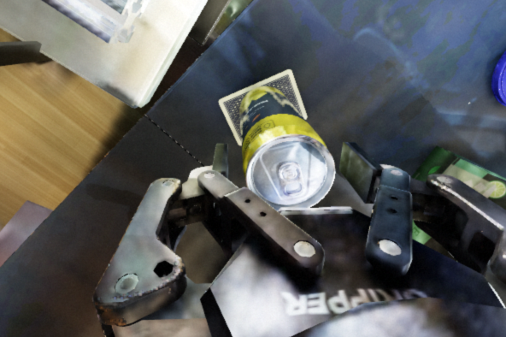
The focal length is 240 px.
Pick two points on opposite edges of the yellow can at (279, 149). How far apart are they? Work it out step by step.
True span ≈ 5.5 cm
Edges: (245, 179), (309, 124)
Span in the image = √((309 - 245)² + (179 - 124)²) = 84 px
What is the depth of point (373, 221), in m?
0.082
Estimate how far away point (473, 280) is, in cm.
6.9
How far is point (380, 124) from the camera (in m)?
0.293
